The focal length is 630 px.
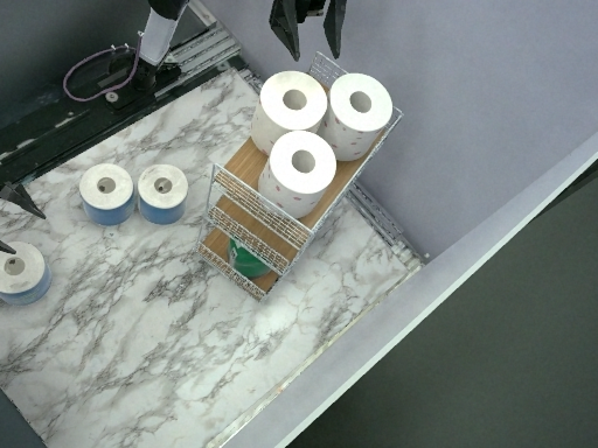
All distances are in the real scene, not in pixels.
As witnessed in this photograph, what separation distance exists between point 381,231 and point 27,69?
0.963 metres

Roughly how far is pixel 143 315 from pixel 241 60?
737 mm

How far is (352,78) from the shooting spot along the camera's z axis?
1075mm

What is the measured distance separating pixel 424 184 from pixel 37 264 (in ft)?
2.785

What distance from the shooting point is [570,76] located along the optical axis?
1.000 m

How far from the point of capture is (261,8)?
1.529m

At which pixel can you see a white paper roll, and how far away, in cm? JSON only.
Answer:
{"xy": [300, 186], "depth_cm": 98.3}

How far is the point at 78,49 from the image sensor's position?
5.208 feet

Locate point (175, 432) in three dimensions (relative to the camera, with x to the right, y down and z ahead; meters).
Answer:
(-0.255, 0.431, 1.307)

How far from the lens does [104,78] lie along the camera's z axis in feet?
5.158

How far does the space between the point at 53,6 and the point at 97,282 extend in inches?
29.47

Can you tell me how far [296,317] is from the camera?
1452 millimetres

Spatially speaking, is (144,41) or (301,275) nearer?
(144,41)

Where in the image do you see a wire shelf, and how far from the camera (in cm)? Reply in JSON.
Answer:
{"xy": [229, 207], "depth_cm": 124.1}

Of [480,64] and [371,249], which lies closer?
[480,64]

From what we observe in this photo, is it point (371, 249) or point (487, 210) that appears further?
point (371, 249)

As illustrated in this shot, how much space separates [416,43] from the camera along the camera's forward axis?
1.212m

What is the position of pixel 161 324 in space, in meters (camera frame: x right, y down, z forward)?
(-0.300, 0.221, 1.382)

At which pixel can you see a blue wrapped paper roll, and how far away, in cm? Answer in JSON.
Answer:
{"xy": [108, 198], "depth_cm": 135.4}

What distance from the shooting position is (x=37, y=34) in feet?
5.179
